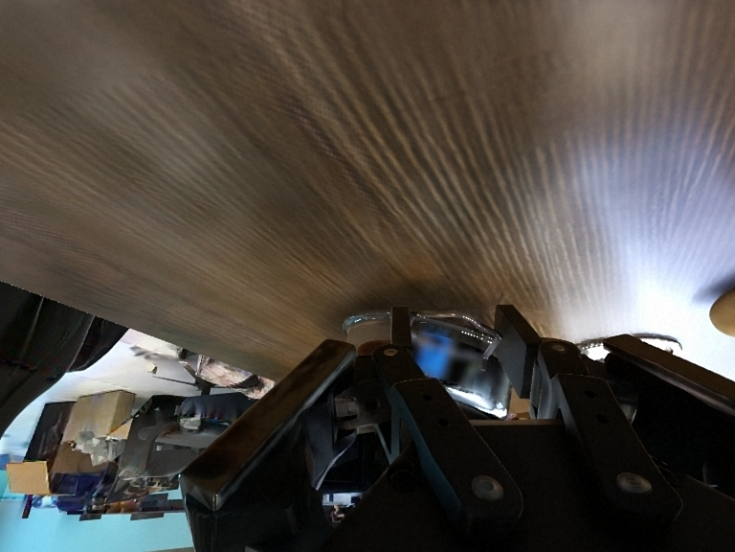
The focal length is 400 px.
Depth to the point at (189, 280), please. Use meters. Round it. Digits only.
0.18
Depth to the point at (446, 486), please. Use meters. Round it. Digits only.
0.07
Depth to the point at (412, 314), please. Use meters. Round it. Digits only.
0.16
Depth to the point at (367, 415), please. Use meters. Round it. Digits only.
0.12
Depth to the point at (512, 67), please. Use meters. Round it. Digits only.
0.10
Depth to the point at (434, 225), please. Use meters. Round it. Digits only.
0.15
